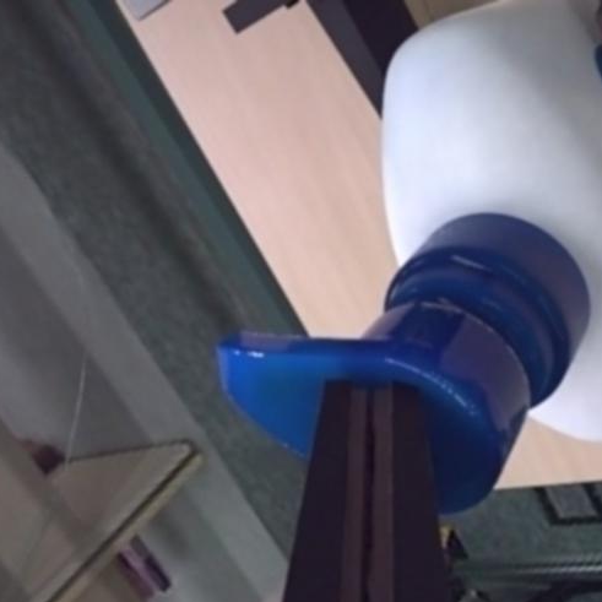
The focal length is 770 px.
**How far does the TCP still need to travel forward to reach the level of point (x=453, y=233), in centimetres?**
3.7 centimetres more.

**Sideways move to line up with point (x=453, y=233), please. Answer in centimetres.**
It's 1.4 centimetres to the right.

